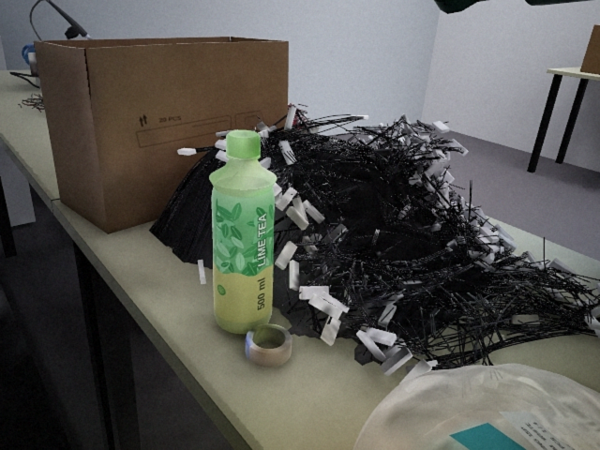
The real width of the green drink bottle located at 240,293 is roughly 0.06 m.
